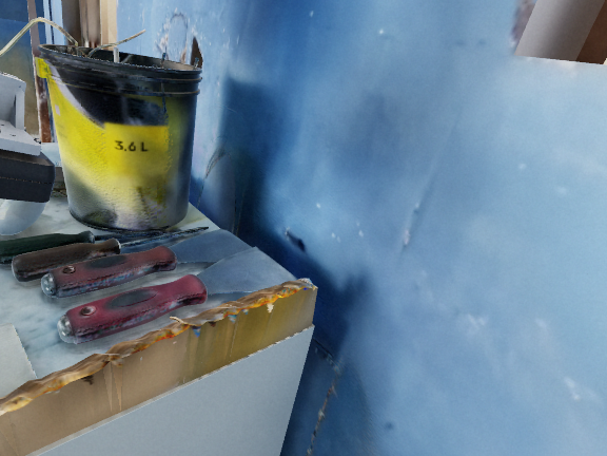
(1) which of point x=137, y=59 and the brown screwdriver seen at x=22, y=265 does the camera see from farther away
A. the brown screwdriver seen at x=22, y=265
B. point x=137, y=59
Solution: B
(2) Measure how much further back point x=196, y=400 is relative to point x=17, y=81.
A. 0.05 meters
B. 0.02 meters
C. 0.01 meters
D. 0.11 meters
Solution: D
(3) Distance of point x=70, y=65 from the lens?
A. 0.14 meters
B. 0.33 meters
C. 0.21 meters
Solution: B
